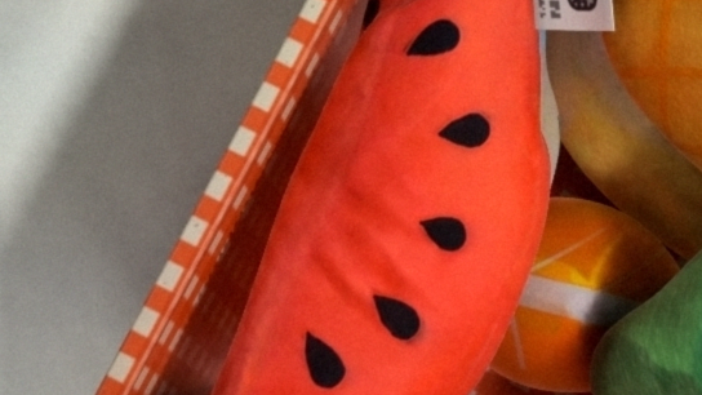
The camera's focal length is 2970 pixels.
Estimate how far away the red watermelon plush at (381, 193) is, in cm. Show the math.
Physical size ≈ 5.4 cm
Endpoints: (298, 161), (535, 255)
Apparent size = √((535 − 298)² + (255 − 161)²) = 255 px
Distance = focal length × physical size ÷ apparent size = 2970 × 5.4 ÷ 255 = 62.9 cm
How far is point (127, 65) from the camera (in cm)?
72.1
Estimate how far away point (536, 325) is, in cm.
66.8
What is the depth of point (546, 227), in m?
0.676
